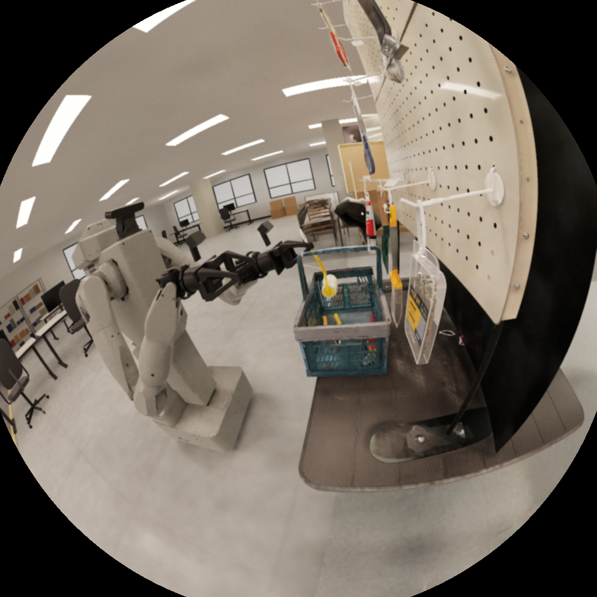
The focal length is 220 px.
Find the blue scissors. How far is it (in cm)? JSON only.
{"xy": [368, 150], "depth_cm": 38.7}
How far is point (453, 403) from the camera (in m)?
0.338
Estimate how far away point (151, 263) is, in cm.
70.9
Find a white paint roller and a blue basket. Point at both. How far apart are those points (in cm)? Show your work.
White paint roller: at (329, 290), depth ≈ 57.2 cm
Blue basket: at (343, 362), depth ≈ 47.8 cm
Gap in the image plane ≈ 17.0 cm
Depth gap = 57.2 - 47.8 = 9.4 cm
Total distance = √(gap in the image plane² + depth gap²) = √(17.0² + 9.4²) = 19.4 cm
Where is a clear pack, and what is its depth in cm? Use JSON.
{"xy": [428, 316], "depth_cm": 16.9}
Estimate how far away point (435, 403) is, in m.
0.355
